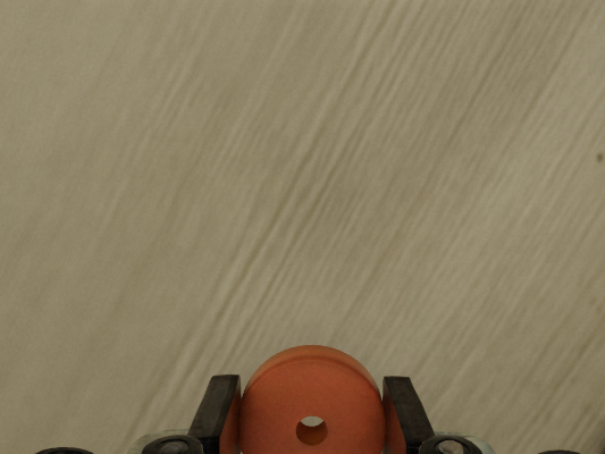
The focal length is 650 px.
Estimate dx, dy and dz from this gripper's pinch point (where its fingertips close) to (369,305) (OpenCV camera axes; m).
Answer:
(0.022, -0.019, 0.064)

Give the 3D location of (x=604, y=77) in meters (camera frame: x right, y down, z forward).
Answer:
(0.101, -0.050, 0.216)

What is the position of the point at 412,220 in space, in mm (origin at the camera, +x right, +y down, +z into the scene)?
(39, -2, 226)

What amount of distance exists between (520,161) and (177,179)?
11.9 centimetres

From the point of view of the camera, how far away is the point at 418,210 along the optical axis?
0.740 ft

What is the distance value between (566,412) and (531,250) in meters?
0.064

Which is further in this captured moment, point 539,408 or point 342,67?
point 539,408

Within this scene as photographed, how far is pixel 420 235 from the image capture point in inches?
8.94

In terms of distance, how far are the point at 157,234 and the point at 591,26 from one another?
16.3cm

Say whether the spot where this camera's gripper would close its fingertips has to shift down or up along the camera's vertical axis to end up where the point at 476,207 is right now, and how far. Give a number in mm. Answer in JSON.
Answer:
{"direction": "up", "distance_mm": 54}

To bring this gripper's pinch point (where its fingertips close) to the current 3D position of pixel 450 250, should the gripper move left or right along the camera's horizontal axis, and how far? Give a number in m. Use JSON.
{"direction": "right", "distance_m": 0.050}

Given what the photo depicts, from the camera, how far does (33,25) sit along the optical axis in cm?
21.6

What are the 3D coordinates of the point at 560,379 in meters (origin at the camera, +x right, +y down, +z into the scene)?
(0.094, 0.056, 0.236)

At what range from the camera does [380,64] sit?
217mm

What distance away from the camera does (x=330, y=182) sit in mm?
224

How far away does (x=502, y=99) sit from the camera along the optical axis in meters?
0.218

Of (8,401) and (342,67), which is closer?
(342,67)

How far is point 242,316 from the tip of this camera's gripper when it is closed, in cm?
7.2

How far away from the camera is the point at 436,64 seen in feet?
0.710

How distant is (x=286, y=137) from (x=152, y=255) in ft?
0.208

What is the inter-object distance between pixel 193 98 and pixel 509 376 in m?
0.150

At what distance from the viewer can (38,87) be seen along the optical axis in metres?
0.220

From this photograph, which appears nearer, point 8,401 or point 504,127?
point 504,127

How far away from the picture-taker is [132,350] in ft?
0.775

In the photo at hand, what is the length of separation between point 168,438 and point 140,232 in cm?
11.5
